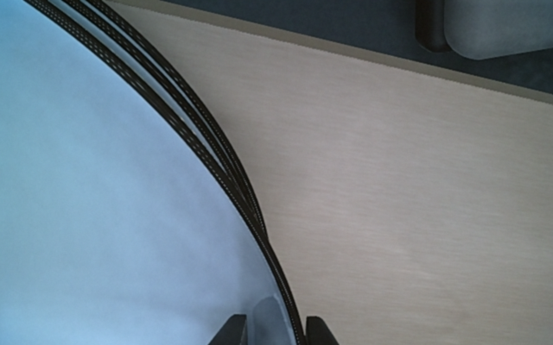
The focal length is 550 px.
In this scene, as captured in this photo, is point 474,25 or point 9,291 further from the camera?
point 474,25

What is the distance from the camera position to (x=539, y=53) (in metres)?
0.898

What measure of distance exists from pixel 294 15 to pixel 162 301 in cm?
72.9

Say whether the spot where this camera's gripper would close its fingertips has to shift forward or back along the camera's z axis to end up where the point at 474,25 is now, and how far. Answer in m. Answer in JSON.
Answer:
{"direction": "forward", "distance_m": 0.540}

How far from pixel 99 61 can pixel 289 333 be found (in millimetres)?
55

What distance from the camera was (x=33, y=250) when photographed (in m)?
0.115

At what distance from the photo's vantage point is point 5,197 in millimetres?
110

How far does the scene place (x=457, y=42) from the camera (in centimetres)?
67.9

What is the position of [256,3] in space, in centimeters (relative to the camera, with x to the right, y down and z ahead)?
(-2.9, -24.1, 78.4)

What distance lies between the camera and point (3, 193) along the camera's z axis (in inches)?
4.30

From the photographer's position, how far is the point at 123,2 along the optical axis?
0.127 meters

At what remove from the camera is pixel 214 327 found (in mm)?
120

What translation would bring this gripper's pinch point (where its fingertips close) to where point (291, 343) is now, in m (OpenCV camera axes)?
(0.003, -0.004, -0.015)

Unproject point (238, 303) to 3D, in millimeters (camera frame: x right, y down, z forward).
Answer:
(-8, 27, 113)

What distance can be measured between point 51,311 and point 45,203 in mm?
27

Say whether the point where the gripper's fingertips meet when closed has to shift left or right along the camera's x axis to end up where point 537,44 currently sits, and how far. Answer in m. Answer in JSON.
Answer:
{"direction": "right", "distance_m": 0.319}

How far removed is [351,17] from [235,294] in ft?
2.490

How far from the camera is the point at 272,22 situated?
0.800m

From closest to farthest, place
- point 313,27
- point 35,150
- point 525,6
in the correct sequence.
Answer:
point 35,150
point 525,6
point 313,27

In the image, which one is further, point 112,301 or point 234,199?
point 112,301

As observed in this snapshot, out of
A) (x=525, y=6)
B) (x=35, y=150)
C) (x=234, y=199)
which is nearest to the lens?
(x=234, y=199)

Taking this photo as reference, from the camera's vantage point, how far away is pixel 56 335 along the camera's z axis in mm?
125

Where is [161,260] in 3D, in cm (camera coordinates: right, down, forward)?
(-2.4, 1.9, 11.6)

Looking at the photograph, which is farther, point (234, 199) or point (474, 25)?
point (474, 25)

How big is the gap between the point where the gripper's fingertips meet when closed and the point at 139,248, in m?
0.034

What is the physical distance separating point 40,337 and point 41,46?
6.9 centimetres

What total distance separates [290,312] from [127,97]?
0.146ft
